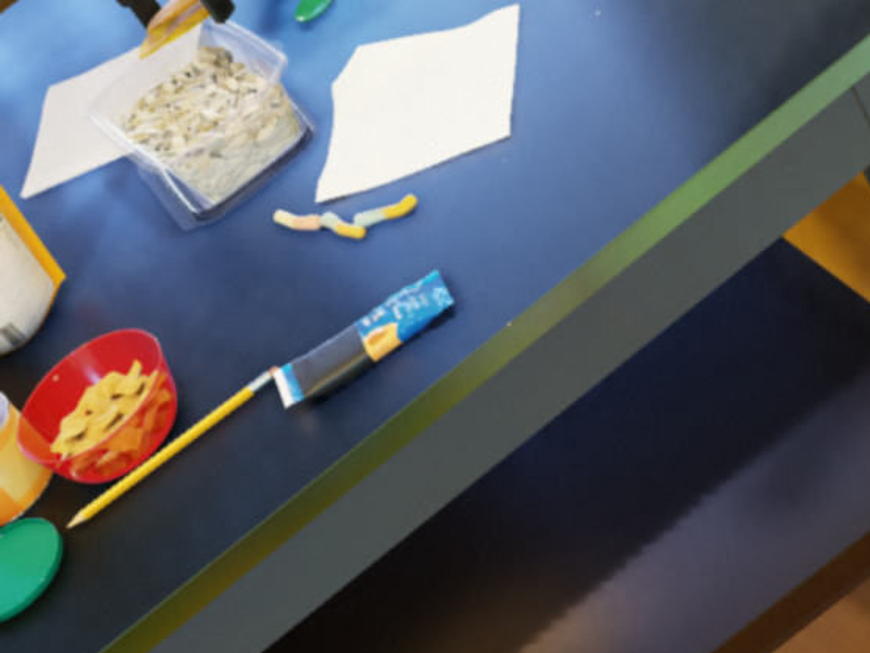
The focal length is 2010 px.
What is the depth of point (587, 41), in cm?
151.5
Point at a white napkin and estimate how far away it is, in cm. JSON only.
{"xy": [456, 71], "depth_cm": 157.0}
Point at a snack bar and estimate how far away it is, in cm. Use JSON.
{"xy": [323, 360], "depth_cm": 136.5}
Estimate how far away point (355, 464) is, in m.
1.31
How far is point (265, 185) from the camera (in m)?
1.59
